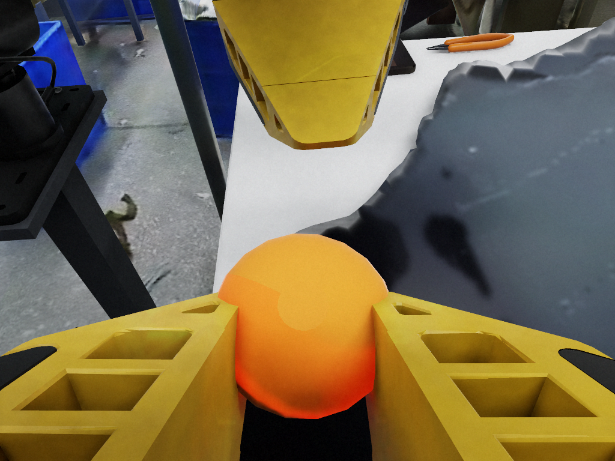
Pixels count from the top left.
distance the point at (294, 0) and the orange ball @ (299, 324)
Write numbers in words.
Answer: ten centimetres
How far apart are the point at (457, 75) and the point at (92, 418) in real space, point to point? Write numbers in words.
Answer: forty-four centimetres
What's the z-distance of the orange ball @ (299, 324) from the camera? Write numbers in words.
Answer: seven centimetres
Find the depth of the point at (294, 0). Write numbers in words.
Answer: twelve centimetres
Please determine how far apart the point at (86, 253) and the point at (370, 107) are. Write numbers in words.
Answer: forty-five centimetres
